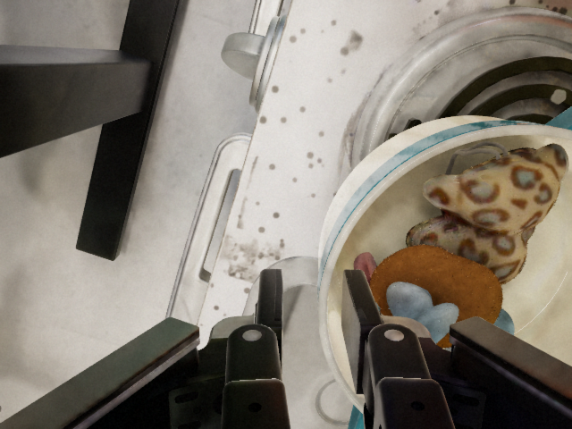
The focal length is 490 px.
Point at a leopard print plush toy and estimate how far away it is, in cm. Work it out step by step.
Position in the image: (482, 207)
Endpoints: (434, 176), (542, 219)
Span in the image = √((542 − 434)² + (219 − 176)²) = 116 px
Actual span ≈ 4.0 cm
Distance from the camera = focal length × actual span / span in the image = 490 × 4.0 / 116 = 16.9 cm
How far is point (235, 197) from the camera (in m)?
0.236
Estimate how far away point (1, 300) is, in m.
0.896
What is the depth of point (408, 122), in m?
0.208
